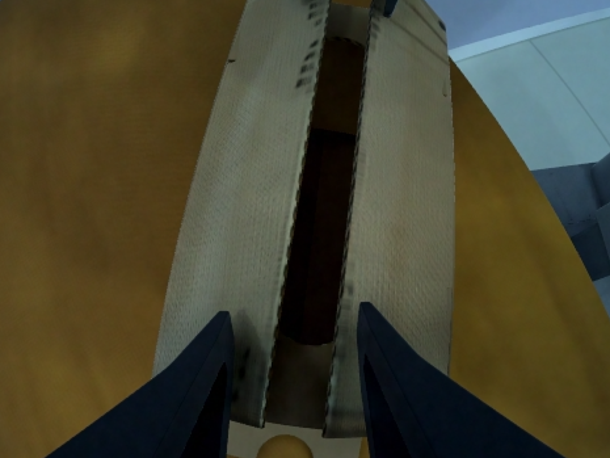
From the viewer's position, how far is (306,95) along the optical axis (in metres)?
0.139

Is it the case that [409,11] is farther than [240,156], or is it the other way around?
[409,11]

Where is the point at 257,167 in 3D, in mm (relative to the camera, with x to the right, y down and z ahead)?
(-17, -21, 140)

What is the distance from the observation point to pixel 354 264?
0.127 metres

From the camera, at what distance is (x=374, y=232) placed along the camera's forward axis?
0.438 ft

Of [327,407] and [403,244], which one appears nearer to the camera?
[327,407]

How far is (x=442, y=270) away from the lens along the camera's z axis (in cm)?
14.9

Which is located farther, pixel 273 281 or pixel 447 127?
pixel 447 127

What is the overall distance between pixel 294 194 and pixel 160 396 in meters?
0.075

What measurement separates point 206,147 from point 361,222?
0.243 feet

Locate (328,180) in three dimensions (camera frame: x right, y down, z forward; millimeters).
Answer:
(19, -39, 320)

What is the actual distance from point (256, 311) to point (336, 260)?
7.23 inches

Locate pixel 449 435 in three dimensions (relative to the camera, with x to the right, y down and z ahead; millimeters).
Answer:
(21, 32, 54)

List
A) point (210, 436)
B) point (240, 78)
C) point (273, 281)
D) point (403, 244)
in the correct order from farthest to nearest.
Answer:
point (240, 78), point (403, 244), point (273, 281), point (210, 436)

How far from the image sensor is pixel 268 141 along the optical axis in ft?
0.466

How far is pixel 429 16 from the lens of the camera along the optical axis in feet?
0.596

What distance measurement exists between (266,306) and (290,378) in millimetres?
39

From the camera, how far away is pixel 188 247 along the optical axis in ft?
0.484

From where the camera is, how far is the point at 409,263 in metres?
0.140

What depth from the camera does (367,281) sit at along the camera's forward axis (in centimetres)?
12.8

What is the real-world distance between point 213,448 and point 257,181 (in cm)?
8.6

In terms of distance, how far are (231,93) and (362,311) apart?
111 mm

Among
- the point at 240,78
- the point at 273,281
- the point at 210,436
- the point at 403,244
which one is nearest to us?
the point at 210,436
